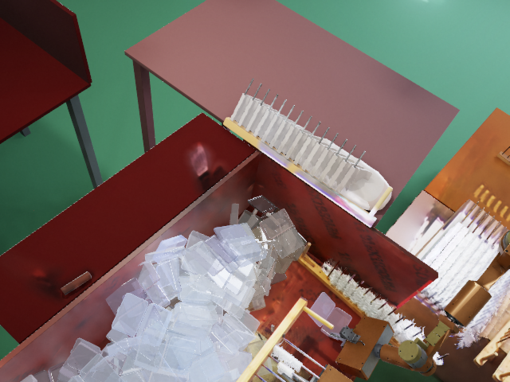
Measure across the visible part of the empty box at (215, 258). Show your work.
Real size ≈ 8.7 cm
Edge pixels: (201, 242), (224, 268)
Apparent size = √((224 - 201)² + (268 - 242)²) = 35 px
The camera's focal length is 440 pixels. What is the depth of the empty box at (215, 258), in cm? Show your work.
Depth = focal length · real size / apparent size = 440 · 8.7 / 35 = 109.4 cm
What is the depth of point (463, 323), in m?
1.000
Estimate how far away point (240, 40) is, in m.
1.493
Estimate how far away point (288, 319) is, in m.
1.150
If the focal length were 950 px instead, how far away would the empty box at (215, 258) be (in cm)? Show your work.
Depth = focal length · real size / apparent size = 950 · 8.7 / 35 = 236.1 cm
